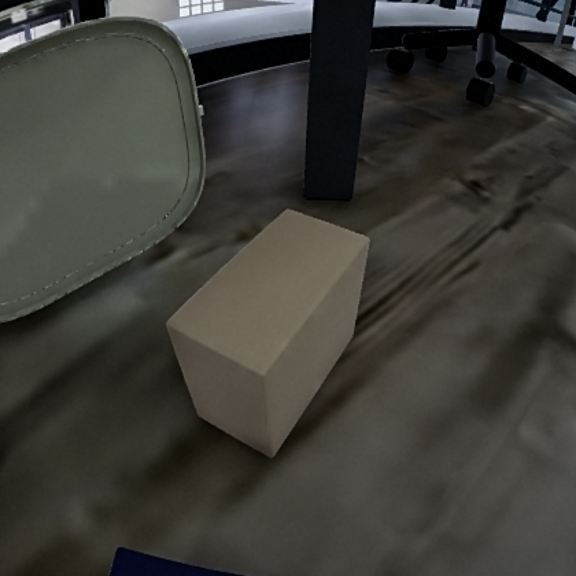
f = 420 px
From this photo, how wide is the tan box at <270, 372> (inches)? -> about 5.4 in
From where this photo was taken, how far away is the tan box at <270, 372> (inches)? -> about 7.0 in
